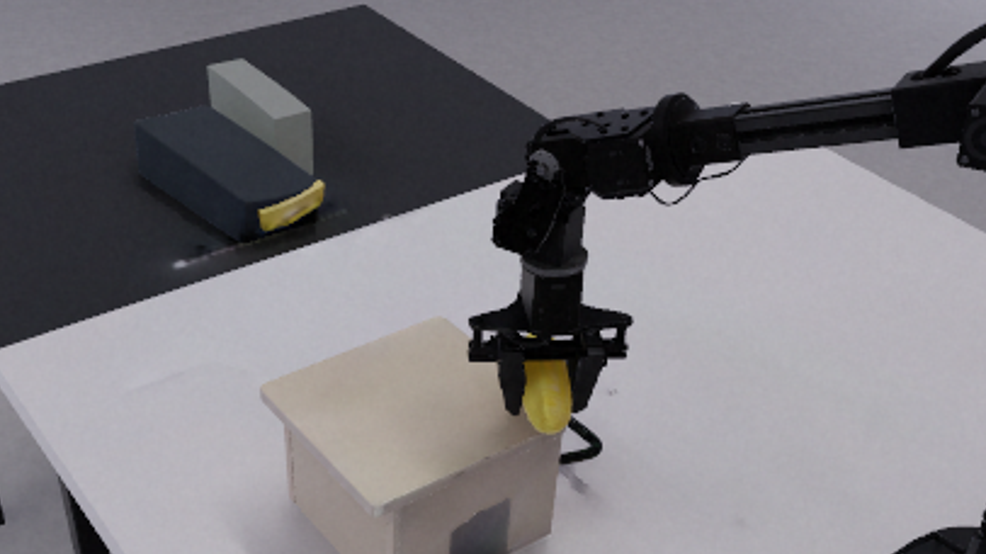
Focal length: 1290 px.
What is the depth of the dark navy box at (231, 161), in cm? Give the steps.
Real span: about 10.8 cm
Edges: (197, 213), (250, 134)
Span in the image = sqrt((250 - 197)^2 + (213 - 134)^2) = 95 px
Depth = focal length * real span / span in the image = 1290 * 10.8 / 95 = 146.7 cm
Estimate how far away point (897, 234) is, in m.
1.26
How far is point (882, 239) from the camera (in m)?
1.25
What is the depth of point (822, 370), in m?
1.08
